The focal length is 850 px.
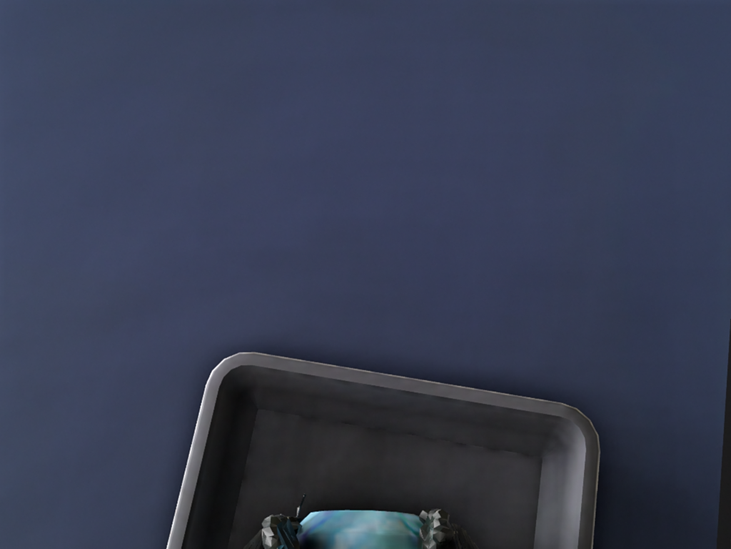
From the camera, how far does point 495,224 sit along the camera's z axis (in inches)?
4.90

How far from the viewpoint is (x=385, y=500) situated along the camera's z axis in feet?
0.36

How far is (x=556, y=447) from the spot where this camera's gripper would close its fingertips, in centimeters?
2.9

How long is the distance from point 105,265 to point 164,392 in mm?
21

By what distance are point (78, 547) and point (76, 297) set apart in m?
0.03

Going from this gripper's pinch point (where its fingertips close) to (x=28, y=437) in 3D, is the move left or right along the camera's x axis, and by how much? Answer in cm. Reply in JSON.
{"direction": "left", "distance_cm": 4.5}

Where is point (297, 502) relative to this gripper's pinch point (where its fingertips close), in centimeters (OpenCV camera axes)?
(-0.9, -0.4, 1.1)

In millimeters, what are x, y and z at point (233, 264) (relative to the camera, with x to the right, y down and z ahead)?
(-19, -1, 123)

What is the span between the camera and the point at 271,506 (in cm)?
10.9

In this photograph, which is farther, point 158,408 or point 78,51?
point 78,51

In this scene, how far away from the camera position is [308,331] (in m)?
0.12

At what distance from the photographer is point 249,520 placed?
109 mm

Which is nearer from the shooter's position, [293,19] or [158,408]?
[158,408]

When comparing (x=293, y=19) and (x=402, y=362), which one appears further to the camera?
(x=293, y=19)

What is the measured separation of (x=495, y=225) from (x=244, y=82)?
4.5cm

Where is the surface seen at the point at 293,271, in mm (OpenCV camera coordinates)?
(-10, 0, 123)

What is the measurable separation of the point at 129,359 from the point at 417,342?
4.0 centimetres

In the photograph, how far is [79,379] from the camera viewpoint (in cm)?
11.8

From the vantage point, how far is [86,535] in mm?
111

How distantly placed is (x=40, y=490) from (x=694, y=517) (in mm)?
85

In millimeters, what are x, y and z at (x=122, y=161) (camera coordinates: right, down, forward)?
(-37, -17, 130)

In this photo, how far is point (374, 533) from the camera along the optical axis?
87mm

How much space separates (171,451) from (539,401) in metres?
0.05

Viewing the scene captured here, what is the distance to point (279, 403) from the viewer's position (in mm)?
113
